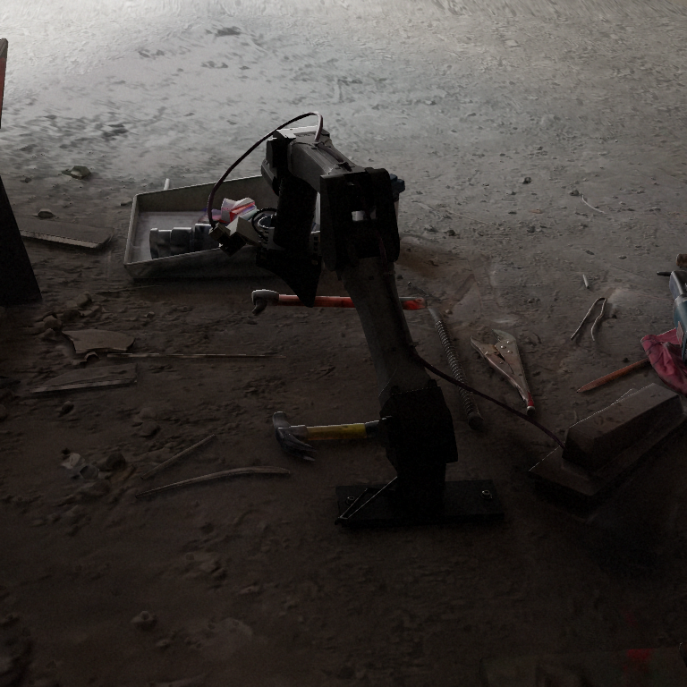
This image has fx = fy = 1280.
[request] Depth of pixel (497, 487) from the viewer?
[reply] The camera is 1.70 m from pixel (497, 487).
[request] Give the 3D distance separating pixel (497, 487) and the silver locking pliers at (512, 370).
[reply] About 0.29 m apart.
[request] Depth reading at the plaster float at (628, 424)?
[reply] The plaster float at (628, 424) sits about 1.74 m away.
